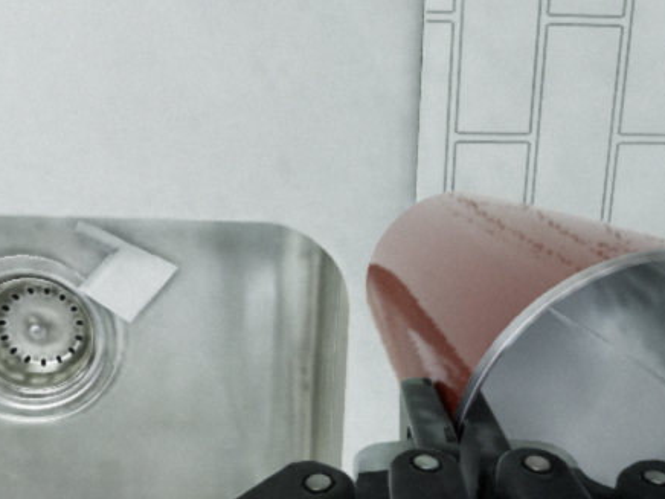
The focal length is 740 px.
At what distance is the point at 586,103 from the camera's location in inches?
12.86

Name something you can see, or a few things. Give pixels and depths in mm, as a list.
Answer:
- small white block [136,284]: 475 mm
- sink drain strainer [35,341]: 515 mm

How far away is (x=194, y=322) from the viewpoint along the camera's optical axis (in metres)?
0.49

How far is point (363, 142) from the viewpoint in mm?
326

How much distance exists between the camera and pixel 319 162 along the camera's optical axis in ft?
1.07

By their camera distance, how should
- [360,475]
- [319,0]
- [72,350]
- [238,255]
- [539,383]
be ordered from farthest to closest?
[72,350]
[238,255]
[319,0]
[539,383]
[360,475]

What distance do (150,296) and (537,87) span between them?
0.28 m

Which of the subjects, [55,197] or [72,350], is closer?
[55,197]

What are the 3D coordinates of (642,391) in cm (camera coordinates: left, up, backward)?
(-9.2, -4.2, -21.7)

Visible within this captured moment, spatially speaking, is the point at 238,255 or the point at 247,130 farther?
the point at 238,255

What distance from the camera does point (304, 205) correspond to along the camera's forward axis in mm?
329

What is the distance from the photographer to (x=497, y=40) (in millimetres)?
317

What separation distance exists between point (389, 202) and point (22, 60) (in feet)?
0.54

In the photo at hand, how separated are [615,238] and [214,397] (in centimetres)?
38.8

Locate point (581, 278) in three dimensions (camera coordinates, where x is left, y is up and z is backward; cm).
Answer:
(-4.7, -0.6, -14.0)

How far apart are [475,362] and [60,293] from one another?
42.0 centimetres

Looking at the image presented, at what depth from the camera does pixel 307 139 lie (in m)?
0.32

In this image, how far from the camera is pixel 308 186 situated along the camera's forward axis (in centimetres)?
32.8
